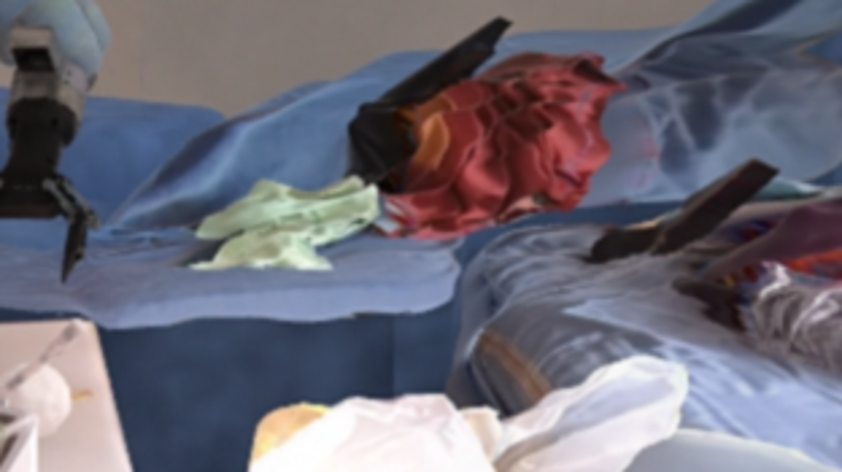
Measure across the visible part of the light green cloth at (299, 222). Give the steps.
Physical size ≈ 25.9 cm
Opposite edges: (202, 222), (369, 222)
Size in the image = 369 - 202 = 167 px
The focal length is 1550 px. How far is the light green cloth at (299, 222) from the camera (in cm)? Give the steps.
Depth = focal length × physical size / size in the image = 1550 × 25.9 / 167 = 240.4 cm
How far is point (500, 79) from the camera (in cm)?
249.2
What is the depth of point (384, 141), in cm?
244.0
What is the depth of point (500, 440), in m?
1.515
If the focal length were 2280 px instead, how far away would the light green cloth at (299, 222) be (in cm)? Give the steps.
Depth = focal length × physical size / size in the image = 2280 × 25.9 / 167 = 353.6 cm
